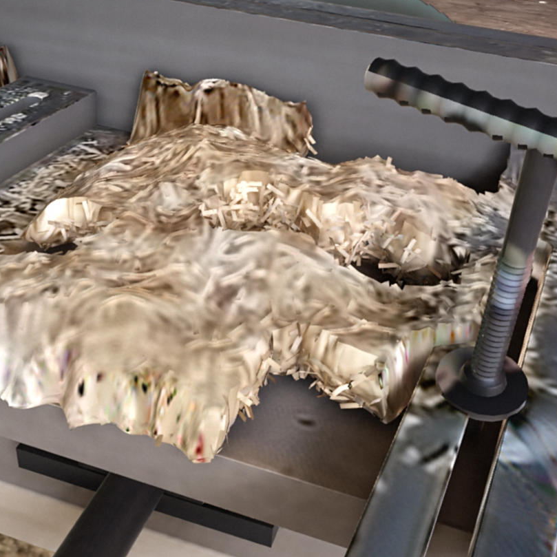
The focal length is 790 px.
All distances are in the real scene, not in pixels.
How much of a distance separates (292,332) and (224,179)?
10.2 cm

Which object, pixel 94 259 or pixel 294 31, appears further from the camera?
pixel 294 31

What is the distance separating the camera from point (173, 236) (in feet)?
1.061

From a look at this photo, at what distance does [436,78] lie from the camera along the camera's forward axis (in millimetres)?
217

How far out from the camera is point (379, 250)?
1.194 feet

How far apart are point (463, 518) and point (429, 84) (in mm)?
138

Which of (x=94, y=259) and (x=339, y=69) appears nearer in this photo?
(x=94, y=259)

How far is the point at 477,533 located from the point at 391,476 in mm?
29

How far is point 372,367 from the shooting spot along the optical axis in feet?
0.900

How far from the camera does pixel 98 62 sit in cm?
47.7

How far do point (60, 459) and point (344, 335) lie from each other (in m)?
0.169

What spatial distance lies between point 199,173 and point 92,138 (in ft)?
0.473

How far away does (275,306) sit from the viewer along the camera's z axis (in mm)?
295

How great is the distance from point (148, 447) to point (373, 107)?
23.2 centimetres

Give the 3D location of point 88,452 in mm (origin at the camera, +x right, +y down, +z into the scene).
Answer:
(-71, 65, 294)

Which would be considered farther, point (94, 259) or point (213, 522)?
point (213, 522)

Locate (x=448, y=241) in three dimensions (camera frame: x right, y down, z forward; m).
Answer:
(0.074, -0.016, 0.344)

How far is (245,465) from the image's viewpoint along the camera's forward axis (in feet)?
0.886

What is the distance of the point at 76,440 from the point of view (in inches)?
11.54

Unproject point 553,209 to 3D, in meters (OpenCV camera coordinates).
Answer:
(0.135, -0.034, 0.390)

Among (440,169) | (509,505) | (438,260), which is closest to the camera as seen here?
(509,505)

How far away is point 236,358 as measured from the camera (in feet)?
0.900

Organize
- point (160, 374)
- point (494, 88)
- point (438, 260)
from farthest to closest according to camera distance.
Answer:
point (494, 88)
point (438, 260)
point (160, 374)
